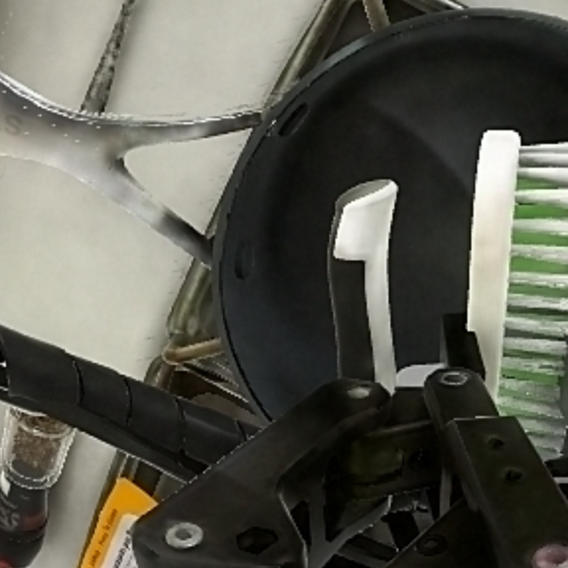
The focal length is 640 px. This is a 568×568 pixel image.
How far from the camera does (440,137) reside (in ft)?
0.808

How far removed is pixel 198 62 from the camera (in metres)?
0.291

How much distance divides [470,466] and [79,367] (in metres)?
0.075

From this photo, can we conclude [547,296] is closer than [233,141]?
Yes

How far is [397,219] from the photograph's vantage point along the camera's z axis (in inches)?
10.19

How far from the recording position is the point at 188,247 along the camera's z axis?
19.8cm

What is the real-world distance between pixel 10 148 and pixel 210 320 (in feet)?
0.600

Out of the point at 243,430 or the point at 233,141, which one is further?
the point at 233,141

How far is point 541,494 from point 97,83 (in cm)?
28.2

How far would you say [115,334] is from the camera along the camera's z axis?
34.0cm

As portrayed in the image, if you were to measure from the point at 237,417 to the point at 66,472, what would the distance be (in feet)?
0.379

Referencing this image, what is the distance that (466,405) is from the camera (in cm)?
10.9

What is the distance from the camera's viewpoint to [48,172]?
320mm

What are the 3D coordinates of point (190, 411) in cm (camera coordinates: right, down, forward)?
(-2.0, 2.7, 13.4)

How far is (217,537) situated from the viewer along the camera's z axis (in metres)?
0.081

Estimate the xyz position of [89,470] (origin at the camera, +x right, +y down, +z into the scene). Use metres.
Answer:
(-0.120, 0.113, 0.371)
